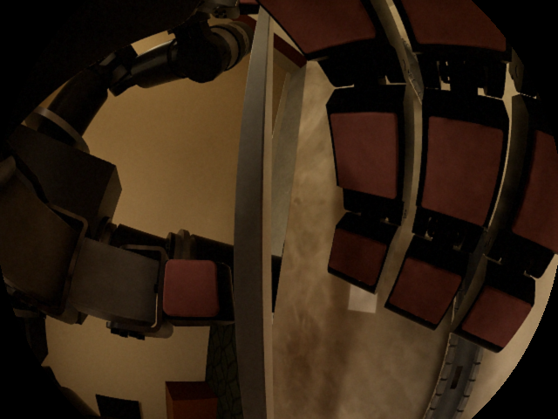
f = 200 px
<question>Which one is closer to the lens, the long grey trunking cover at [251, 367] or the surface at [288, 388], in this image?</question>
<answer>the long grey trunking cover at [251, 367]</answer>
<question>Report the depth value at the surface at [247, 92].</question>
<answer>0.067 m</answer>
<question>Depth estimate for the surface at [126, 78], please.</question>
<answer>0.328 m</answer>
<question>Which is farther from the spot the photo was taken from, the surface at [317, 78] or the surface at [309, 320]?</question>
<answer>the surface at [317, 78]</answer>
<question>Give me the depth of the surface at [222, 27].</question>
<answer>0.236 m</answer>
